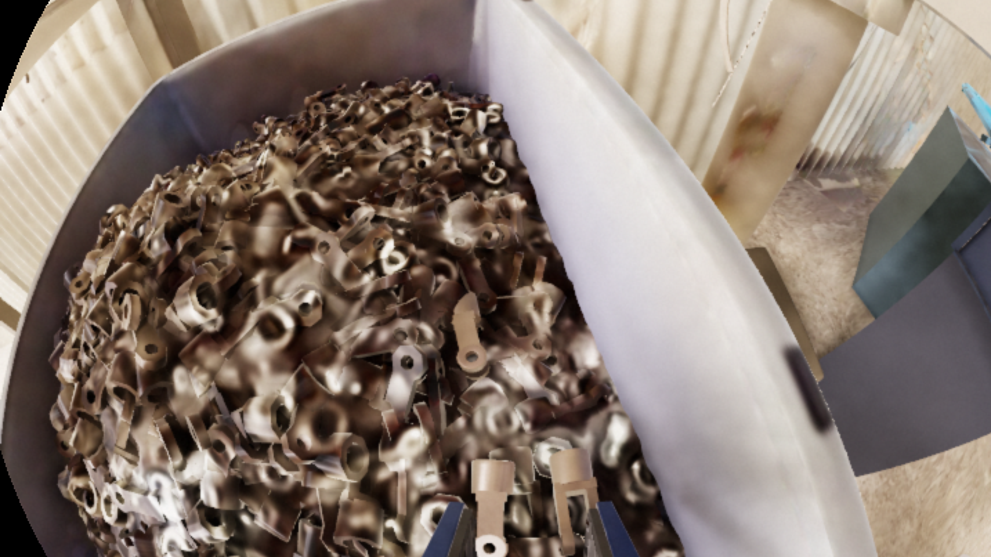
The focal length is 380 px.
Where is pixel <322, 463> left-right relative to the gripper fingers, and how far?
My estimate is 60mm to the left.

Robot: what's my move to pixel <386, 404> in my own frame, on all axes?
47mm to the left, 26mm up and 36mm forward in the hand's frame.

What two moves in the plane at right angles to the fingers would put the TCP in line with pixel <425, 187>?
Move the gripper 51mm to the left and 114mm up.

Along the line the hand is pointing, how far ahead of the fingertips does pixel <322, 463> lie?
About 13mm.

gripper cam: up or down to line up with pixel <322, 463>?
Up, in the image.

